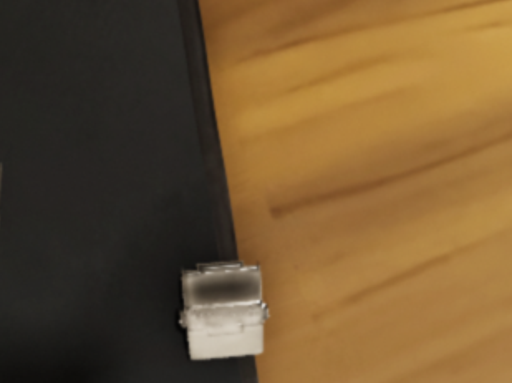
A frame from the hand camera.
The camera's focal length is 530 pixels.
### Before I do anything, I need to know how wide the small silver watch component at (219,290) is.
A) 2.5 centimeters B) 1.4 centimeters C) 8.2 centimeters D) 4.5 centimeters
A

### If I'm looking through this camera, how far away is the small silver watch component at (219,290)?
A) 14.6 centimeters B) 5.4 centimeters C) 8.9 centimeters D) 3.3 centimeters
A

